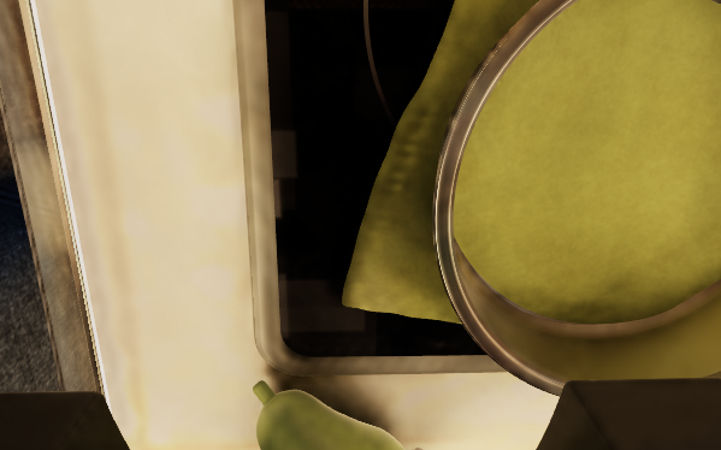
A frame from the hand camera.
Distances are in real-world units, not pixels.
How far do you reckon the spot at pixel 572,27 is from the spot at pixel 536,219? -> That's roughly 4.5 centimeters.
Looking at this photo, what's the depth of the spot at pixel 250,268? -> Looks like 13.5 centimeters.
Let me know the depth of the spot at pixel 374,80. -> Somewhere near 11.7 centimeters.
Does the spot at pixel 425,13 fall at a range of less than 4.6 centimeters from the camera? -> no
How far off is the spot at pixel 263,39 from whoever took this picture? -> It's roughly 11.3 centimeters from the lens.
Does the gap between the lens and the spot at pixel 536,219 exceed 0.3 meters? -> no
